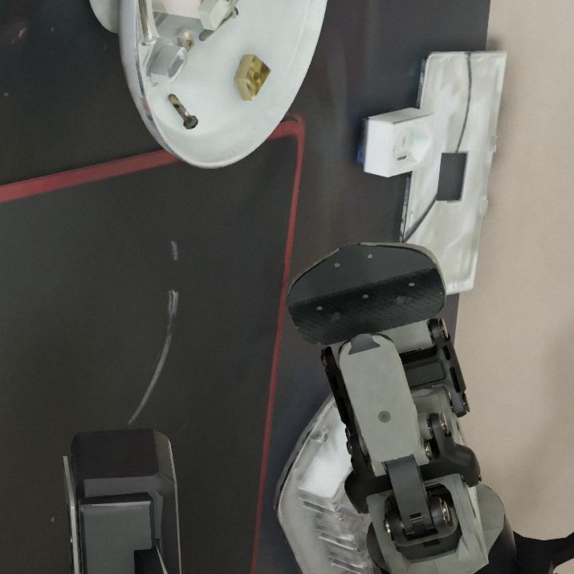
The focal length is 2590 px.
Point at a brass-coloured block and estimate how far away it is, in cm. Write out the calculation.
Position in the image: (246, 72)
Edges: (240, 92), (260, 59)
Apparent size = √((260 − 240)² + (92 − 59)²) = 39 px
Physical size ≈ 1.5 cm
Depth = focal length × physical size ÷ apparent size = 2590 × 1.5 ÷ 39 = 99.6 cm
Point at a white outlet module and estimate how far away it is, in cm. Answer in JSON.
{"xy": [382, 140], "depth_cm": 115.8}
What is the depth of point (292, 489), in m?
1.17
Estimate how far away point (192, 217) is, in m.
1.04
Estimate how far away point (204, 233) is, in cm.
105.6
